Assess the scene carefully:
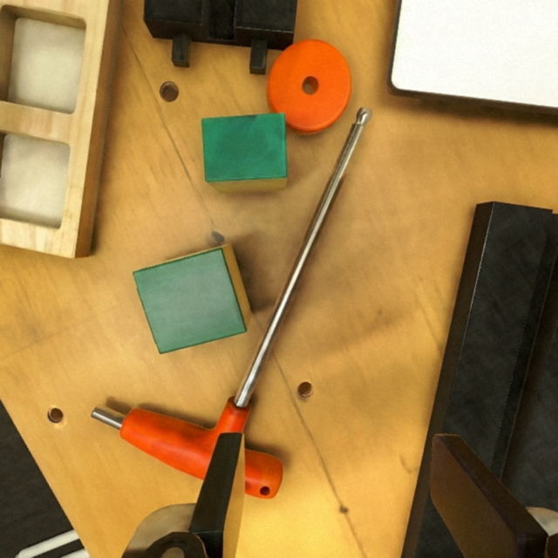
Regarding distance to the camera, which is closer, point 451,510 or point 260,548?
point 451,510

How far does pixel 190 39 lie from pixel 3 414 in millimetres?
1413

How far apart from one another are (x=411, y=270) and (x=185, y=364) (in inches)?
4.80

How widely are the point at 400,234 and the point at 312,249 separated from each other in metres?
0.043

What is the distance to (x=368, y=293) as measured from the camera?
0.170 meters

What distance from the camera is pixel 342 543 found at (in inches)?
7.42

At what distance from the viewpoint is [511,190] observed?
16.1 centimetres

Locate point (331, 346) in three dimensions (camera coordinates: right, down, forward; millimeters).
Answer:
(26, 34, 174)

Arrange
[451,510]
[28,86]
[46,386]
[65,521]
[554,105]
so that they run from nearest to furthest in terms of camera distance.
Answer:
[451,510] < [554,105] < [28,86] < [46,386] < [65,521]

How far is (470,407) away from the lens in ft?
0.523

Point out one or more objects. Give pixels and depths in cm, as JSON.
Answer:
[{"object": "orange disc", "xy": [300, 108], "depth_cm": 15.1}]

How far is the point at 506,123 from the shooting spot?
0.158 metres

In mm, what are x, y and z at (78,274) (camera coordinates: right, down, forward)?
(-100, -2, 174)

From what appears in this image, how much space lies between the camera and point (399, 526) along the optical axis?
18.6 centimetres

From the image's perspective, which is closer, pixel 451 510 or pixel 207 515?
pixel 207 515

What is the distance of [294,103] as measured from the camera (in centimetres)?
15.1

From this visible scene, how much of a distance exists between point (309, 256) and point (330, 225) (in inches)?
0.74

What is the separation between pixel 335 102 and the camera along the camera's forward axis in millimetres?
150
